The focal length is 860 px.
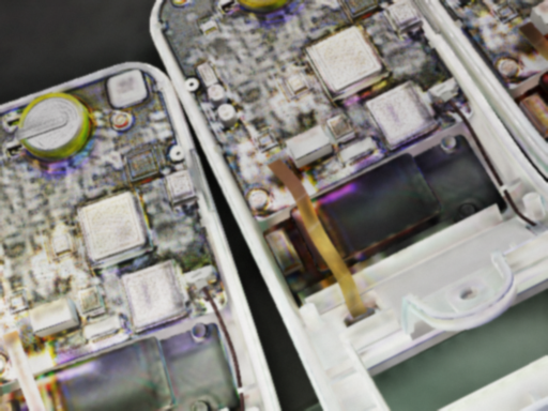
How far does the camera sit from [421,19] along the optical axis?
243mm

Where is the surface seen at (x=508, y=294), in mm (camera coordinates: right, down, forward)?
(48, 18, 176)

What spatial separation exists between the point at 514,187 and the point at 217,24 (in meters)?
0.098

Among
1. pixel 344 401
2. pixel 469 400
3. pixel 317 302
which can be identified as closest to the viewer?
pixel 469 400

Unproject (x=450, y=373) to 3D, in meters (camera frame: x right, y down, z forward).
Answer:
(0.047, 0.045, 0.230)

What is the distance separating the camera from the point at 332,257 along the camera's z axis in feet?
0.723

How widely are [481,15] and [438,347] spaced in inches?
3.70

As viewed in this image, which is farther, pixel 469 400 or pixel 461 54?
pixel 461 54

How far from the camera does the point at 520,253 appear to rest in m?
0.201

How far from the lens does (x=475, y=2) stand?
244 millimetres

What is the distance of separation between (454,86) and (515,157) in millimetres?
26

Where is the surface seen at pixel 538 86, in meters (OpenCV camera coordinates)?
(0.073, -0.033, 0.237)

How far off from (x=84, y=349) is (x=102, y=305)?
0.012 metres

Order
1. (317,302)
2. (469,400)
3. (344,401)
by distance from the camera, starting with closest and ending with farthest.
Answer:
(469,400) → (344,401) → (317,302)

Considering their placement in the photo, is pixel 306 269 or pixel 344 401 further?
pixel 306 269

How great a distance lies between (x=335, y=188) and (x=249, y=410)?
64 mm

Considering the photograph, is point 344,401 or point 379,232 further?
point 379,232

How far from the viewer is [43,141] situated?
0.244m

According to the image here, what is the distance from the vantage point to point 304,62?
9.64 inches

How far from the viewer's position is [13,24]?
27.7 centimetres

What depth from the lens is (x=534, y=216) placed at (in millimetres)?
217

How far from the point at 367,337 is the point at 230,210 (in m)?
0.063

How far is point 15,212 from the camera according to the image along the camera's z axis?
0.241m
